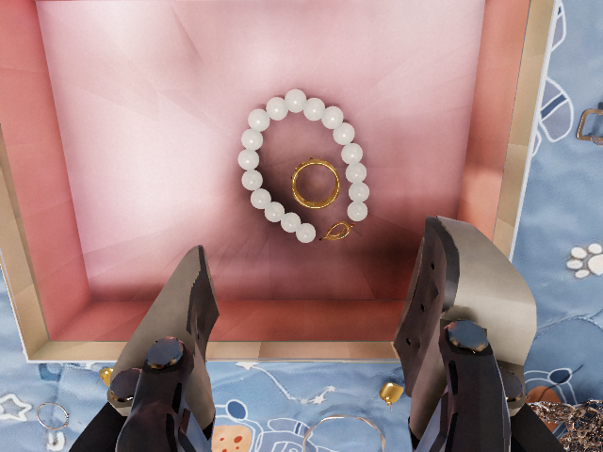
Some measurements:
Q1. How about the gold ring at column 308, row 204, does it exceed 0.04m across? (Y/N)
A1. N

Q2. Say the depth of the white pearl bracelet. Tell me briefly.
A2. That's 0.171m.

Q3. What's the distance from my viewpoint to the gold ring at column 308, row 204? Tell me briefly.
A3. Roughly 0.173m from the viewpoint.

